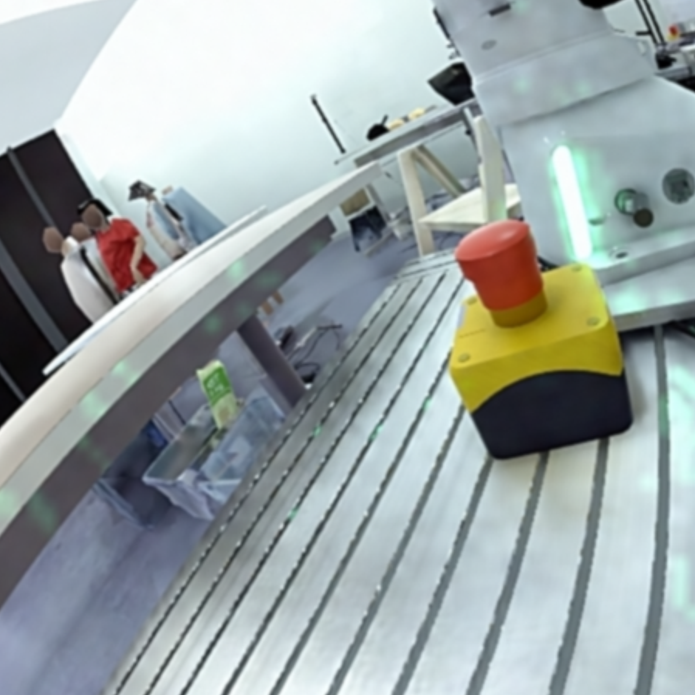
Question: Could you check if pixel <523, 273> is closer to the camera than 30cm? Answer yes or no.
Answer: yes

Question: quick q: the emergency stop button at <567, 372> under 9cm from the cam? Answer yes or no.
Answer: no

Question: pixel <172, 545> or pixel <194, 364> nearer to camera
Answer: pixel <194, 364>

Question: I'd like the distance from the camera to pixel <421, 427>. [cm]
Answer: 28.0cm

Question: Which is nearer in depth, pixel <197, 527> or pixel <427, 253>?
Answer: pixel <427, 253>

Question: What's the distance from my viewpoint to pixel <259, 558>? [cm]
Answer: 25.6cm

